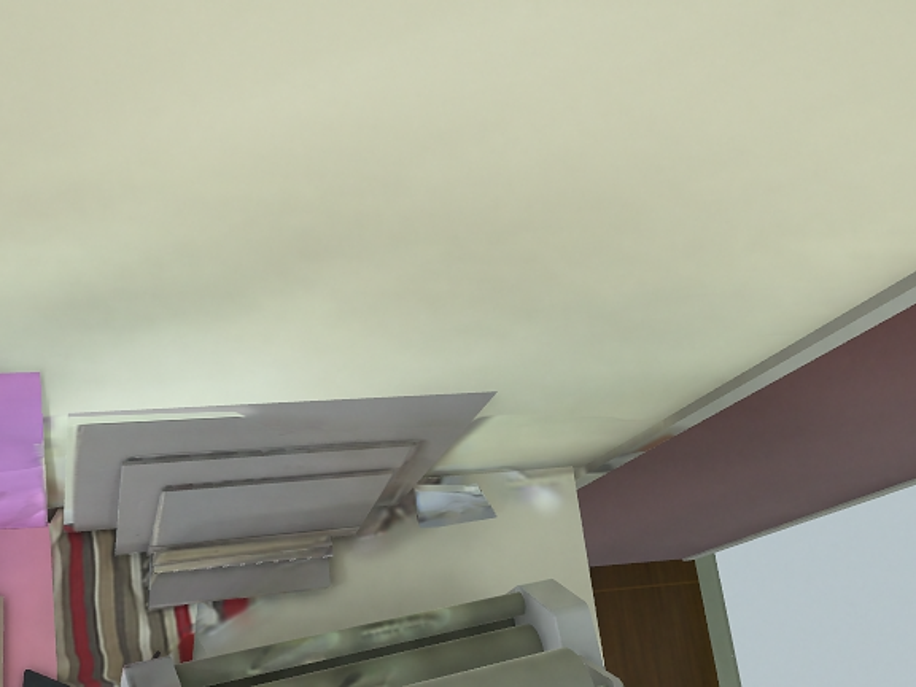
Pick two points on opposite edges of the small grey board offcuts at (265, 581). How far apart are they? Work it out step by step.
True size ≈ 21.5 cm
Edge pixels: (149, 581), (330, 581)
Size in the image = 330 - 149 = 181 px
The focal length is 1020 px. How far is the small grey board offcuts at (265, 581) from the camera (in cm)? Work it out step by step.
Depth = focal length × true size / size in the image = 1020 × 21.5 / 181 = 121.2 cm
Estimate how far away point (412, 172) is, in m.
0.603
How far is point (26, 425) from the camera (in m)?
0.901
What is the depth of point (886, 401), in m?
1.347
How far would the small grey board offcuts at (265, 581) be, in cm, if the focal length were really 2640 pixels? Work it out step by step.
Depth = focal length × true size / size in the image = 2640 × 21.5 / 181 = 313.6 cm
